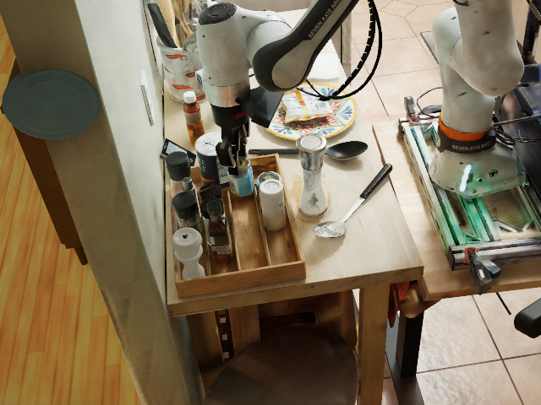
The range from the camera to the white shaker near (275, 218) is 4.7 ft.
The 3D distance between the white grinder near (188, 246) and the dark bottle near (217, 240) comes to 0.3 ft.
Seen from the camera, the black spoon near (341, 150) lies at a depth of 5.4 ft.
